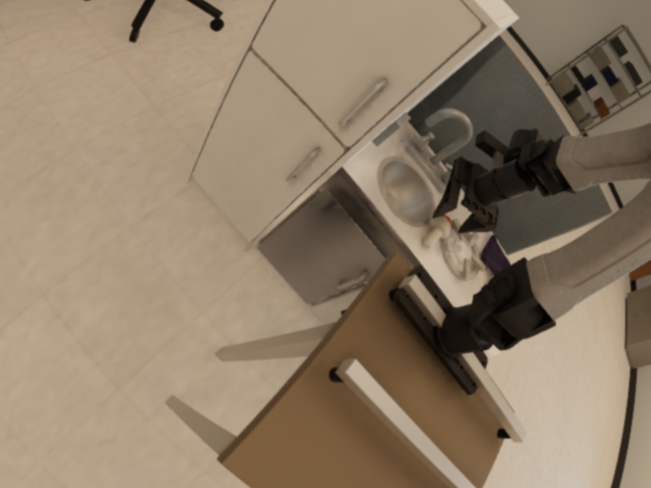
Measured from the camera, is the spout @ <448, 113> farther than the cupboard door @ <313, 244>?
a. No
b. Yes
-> a
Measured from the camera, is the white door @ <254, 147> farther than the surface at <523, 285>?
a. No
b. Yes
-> b
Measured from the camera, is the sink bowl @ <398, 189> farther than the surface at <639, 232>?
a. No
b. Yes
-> b
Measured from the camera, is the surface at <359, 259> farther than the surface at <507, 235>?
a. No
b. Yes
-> a
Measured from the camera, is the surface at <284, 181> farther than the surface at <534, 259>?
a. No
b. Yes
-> b
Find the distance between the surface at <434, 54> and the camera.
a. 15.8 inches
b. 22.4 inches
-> a
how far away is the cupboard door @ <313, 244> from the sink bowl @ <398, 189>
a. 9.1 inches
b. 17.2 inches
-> a
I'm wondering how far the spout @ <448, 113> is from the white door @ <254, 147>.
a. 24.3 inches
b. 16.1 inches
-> b
